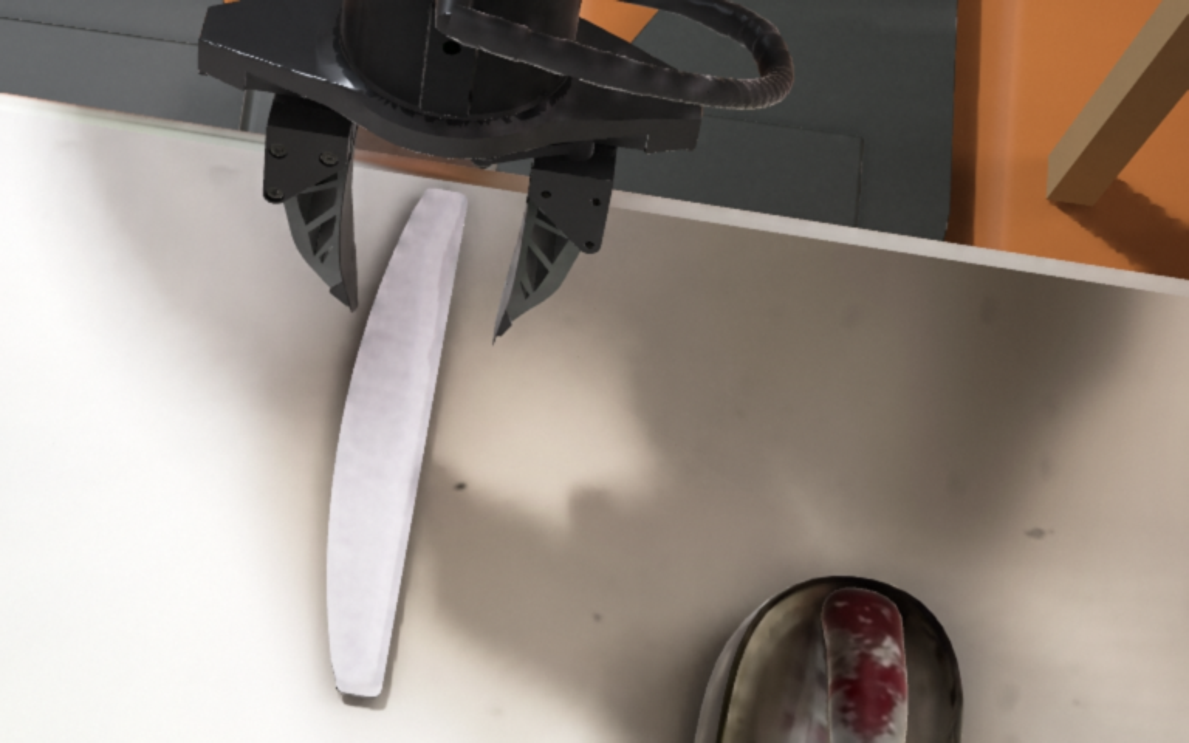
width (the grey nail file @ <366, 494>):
3 cm.
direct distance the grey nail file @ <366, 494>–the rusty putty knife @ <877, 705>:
19 cm.
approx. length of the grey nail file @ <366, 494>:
18 cm.
